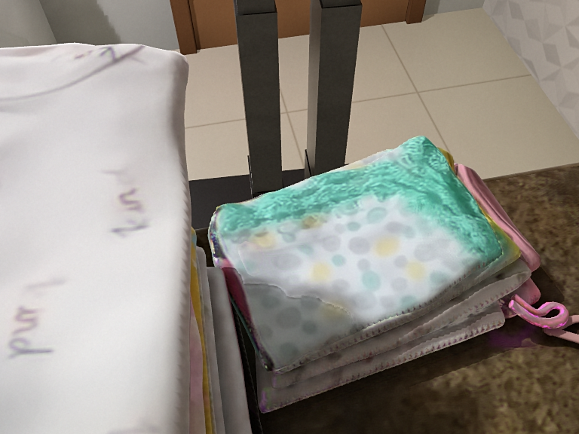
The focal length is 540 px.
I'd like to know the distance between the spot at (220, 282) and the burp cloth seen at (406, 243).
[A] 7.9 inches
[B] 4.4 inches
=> B
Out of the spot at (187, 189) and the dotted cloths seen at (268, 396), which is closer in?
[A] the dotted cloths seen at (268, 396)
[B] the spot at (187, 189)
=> B
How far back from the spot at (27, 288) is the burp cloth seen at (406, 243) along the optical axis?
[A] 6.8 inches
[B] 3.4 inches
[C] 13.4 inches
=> A
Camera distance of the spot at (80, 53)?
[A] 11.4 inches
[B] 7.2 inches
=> B
